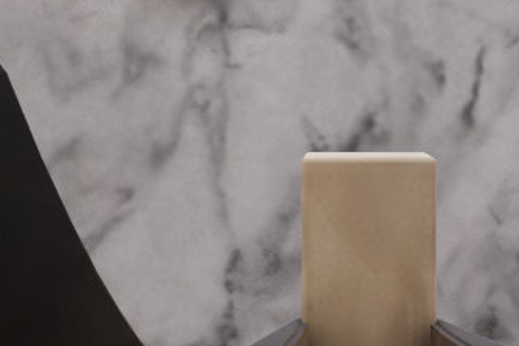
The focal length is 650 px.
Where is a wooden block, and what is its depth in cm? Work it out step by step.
Location: (349, 210)
Endpoints: (302, 258), (436, 258)
Size in the image = 436 - 302 = 134 px
Actual size ~ 2.4 cm
Distance = focal length * actual size / size in the image = 650 * 2.4 / 134 = 11.6 cm
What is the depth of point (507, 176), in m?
0.223
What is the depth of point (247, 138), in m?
0.225
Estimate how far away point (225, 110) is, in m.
0.226
